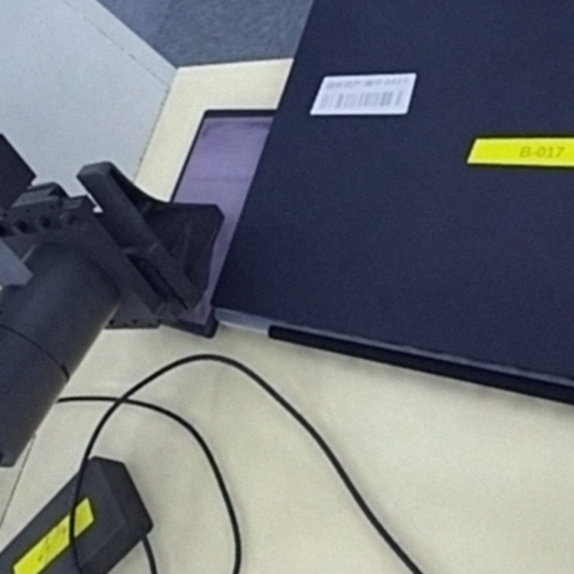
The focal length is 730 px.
| the spot at <210, 438> depth (from camera) | 435 millimetres |
| camera-to-spot at <24, 108> distance | 482 millimetres |
| the spot at <215, 462> camera distance | 425 millimetres |
| depth of the spot at <223, 163> | 497 millimetres |
